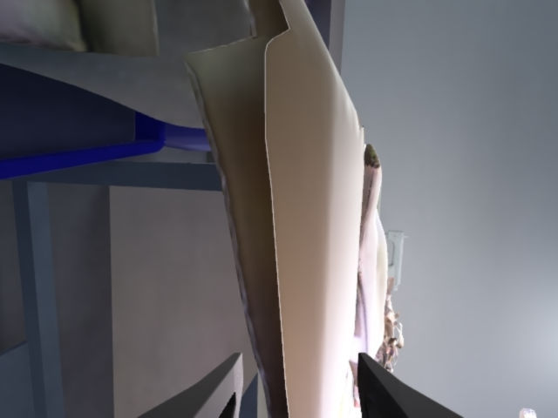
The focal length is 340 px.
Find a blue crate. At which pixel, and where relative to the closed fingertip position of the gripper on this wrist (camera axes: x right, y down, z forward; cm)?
(156,128), offset (-22.7, -20.8, 48.9)

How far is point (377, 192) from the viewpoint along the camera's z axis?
0.557 meters

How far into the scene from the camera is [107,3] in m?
0.191

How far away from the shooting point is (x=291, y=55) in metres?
0.167

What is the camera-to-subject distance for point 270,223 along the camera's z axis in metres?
0.197

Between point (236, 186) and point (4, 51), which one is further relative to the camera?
point (4, 51)

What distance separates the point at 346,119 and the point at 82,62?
22.1 cm

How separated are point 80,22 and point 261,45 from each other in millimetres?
92

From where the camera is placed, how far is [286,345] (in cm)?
18.7

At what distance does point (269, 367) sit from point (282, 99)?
0.159m

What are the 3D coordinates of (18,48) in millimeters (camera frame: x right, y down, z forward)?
(-183, -114, 252)

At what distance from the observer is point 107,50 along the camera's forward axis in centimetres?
19.5

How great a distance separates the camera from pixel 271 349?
0.688 feet

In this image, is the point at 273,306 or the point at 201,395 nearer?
the point at 201,395

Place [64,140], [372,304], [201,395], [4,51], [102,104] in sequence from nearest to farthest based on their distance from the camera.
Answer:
[201,395], [4,51], [64,140], [102,104], [372,304]

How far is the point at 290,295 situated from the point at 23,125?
1.330 ft

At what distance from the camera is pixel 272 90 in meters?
0.154

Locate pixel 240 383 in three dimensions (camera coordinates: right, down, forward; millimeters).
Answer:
(-15, 67, 131)
